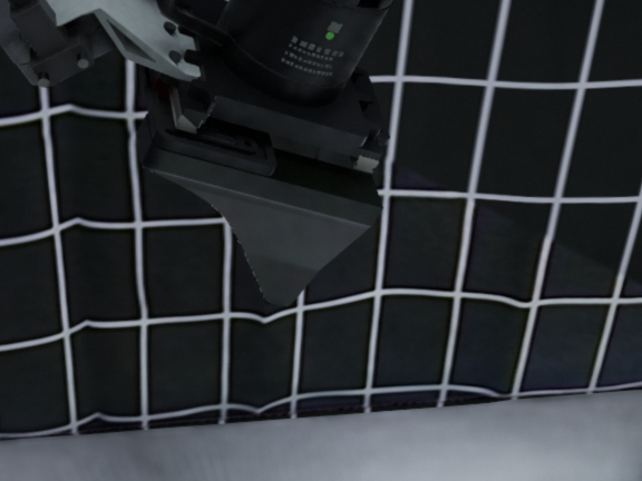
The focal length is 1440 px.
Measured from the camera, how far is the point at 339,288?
0.918 metres

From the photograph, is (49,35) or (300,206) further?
(300,206)

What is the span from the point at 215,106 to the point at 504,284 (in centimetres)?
41.6

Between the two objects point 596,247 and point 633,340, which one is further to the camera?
point 633,340

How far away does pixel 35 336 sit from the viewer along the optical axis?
87.8 cm

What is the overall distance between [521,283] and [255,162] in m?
0.401

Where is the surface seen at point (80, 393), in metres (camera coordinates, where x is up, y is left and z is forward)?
(-0.099, 0.155, 0.928)

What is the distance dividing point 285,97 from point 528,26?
0.270 meters

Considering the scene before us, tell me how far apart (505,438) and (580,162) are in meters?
0.199

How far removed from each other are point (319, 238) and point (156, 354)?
0.346 m

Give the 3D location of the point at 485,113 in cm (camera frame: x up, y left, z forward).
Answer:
(7.4, -9.5, 83.6)

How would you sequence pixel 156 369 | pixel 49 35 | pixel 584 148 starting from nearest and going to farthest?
pixel 49 35 → pixel 584 148 → pixel 156 369

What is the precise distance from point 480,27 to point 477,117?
64mm

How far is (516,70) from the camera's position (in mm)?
813

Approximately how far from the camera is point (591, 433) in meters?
0.948

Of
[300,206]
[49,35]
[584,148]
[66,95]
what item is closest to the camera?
[49,35]

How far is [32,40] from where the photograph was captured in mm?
532

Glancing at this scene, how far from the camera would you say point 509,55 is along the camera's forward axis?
2.645 ft

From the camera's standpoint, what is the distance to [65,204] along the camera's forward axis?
0.828 m

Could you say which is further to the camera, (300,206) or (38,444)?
(38,444)

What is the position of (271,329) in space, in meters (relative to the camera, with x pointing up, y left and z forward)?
(-0.056, 0.032, 0.917)

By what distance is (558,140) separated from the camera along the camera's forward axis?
847 millimetres

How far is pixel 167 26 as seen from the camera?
22.15 inches
